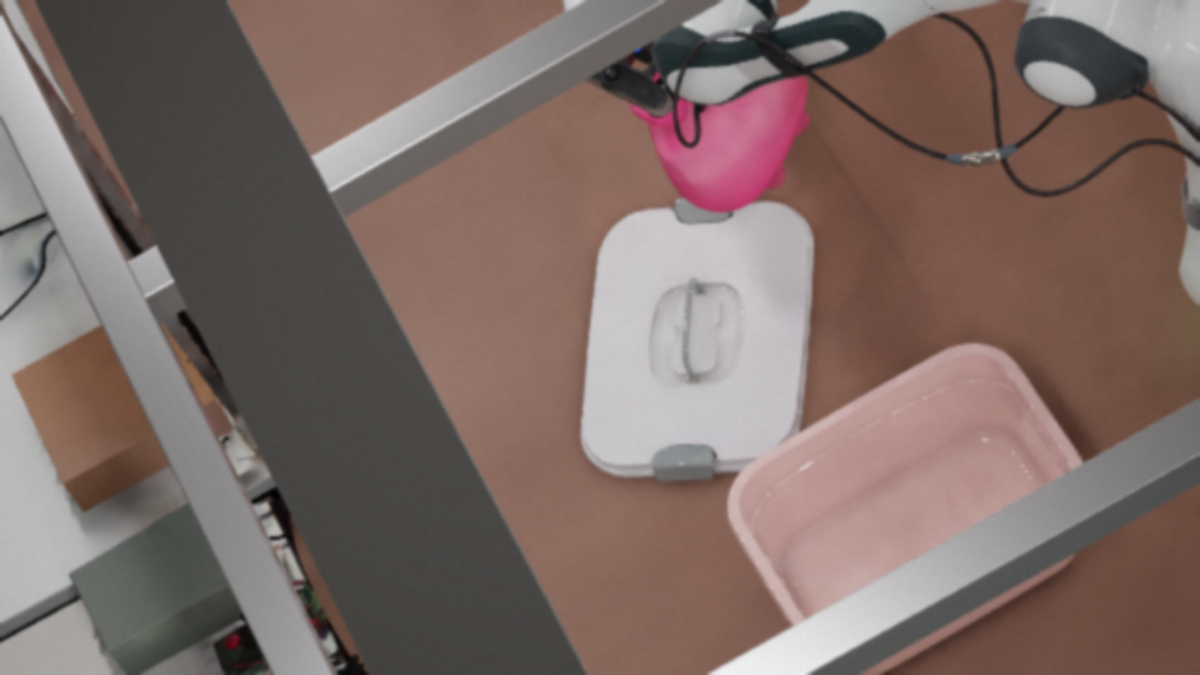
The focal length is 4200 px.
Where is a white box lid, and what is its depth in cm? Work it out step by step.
Pixel: (728, 295)
Edge pixels: (589, 332), (807, 348)
Span in pixels = √((807 - 589)² + (348 - 332)²) = 219 px
Actual span ≈ 24.6 cm
Distance = focal length × actual span / span in pixels = 4200 × 24.6 / 219 = 471.8 cm
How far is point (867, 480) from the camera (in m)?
4.35
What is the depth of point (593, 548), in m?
4.42
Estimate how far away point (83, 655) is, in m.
4.53
